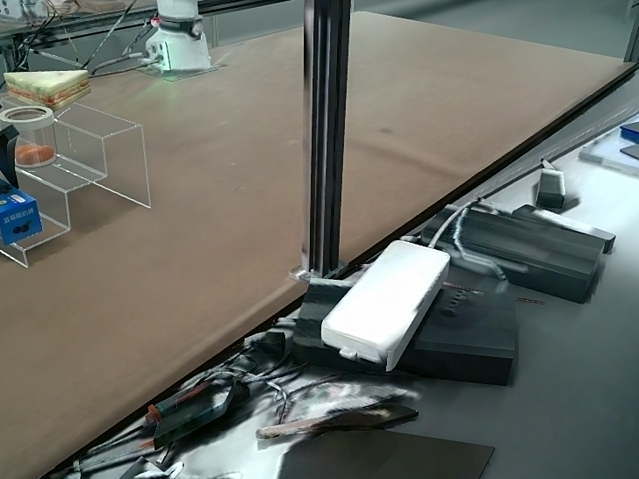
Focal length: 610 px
(1) Does the camera see point (294, 91) at a greater distance than the blue box at pixel (15, 220)? Write 1 for yes and 0 for no.
Solution: 1
(2) Tell me the distance from the camera to the power supply at pixel (525, 242). Report lengths in m. Just the number.
Solution: 0.900
(3) How much distance separates the camera from the white adapter at pixel (354, 334) in m? Just the number.
Solution: 0.664
(4) Find the depth of point (237, 169). Report lengths in m. Just the number.
Solution: 1.218
(5) Who's farther from the camera here, point (367, 359) or point (138, 94)?
Solution: point (138, 94)
(6) What's the camera's distance to point (477, 371) in m? Just the number.
Solution: 0.712
